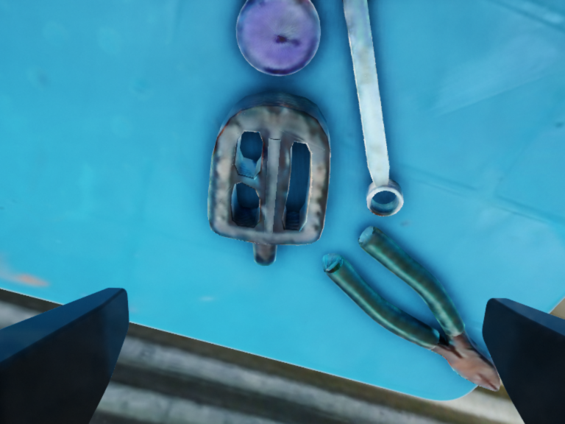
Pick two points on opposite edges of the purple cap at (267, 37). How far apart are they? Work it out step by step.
Real size ≈ 3.8 cm
Opposite edges: (236, 37), (320, 37)
Apparent size = 320 − 236 = 84 px
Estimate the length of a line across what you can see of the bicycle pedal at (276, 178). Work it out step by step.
Real size ≈ 6.2 cm
Opposite edges: (209, 173), (328, 183)
Apparent size = √((328 − 209)² + (183 − 173)²) = 119 px
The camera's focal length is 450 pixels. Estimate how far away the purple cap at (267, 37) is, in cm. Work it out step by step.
Distance = focal length × real size / apparent size = 450 × 3.8 / 84 = 20.4 cm
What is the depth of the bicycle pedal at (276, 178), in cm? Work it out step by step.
Distance = focal length × real size / apparent size = 450 × 6.2 / 119 = 23.4 cm
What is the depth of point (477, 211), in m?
0.264
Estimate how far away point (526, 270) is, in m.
0.287
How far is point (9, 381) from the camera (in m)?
0.065
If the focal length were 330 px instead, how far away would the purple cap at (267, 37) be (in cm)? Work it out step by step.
Distance = focal length × real size / apparent size = 330 × 3.8 / 84 = 14.9 cm
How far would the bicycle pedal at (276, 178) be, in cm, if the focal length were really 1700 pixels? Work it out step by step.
Distance = focal length × real size / apparent size = 1700 × 6.2 / 119 = 88.6 cm
